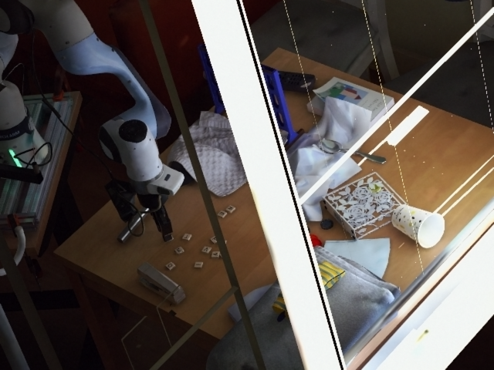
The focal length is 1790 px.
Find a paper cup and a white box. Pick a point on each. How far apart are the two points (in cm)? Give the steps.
Paper cup: pixel (402, 220), depth ≈ 426.7 cm
White box: pixel (363, 190), depth ≈ 441.1 cm
Gap across the image ≈ 11.2 cm
Depth gap = 441.1 - 426.7 = 14.4 cm
Distance = √(gap across the image² + depth gap²) = √(11.2² + 14.4²) = 18.2 cm
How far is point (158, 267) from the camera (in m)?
4.413
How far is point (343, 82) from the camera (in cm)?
474.5
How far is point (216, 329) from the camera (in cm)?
421.9
